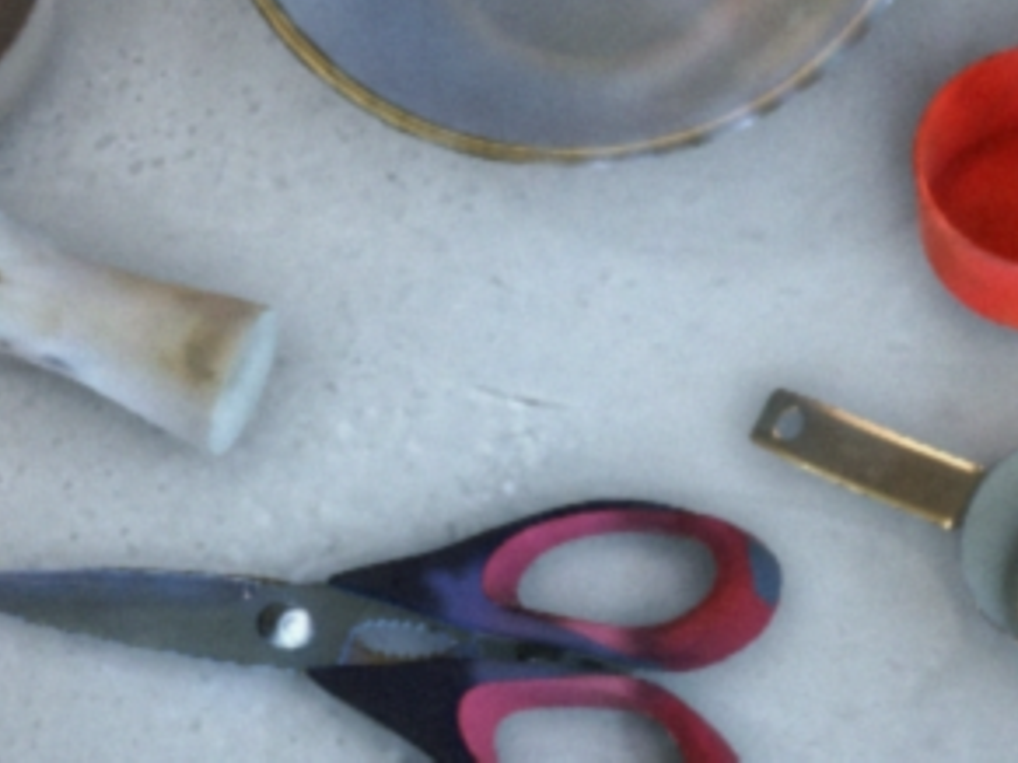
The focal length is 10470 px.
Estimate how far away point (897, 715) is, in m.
2.766
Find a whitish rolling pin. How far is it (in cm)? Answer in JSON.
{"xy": [155, 327], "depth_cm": 276.9}
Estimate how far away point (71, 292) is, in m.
2.776
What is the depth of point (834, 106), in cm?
282.8
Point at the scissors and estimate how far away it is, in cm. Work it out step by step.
Location: (257, 614)
Edges: (67, 630), (761, 630)
Size in the image = 761 − 67 = 694 px
True size ≈ 18.4 cm
Distance = focal length × true size / size in the image = 10470 × 18.4 / 694 = 277.6 cm
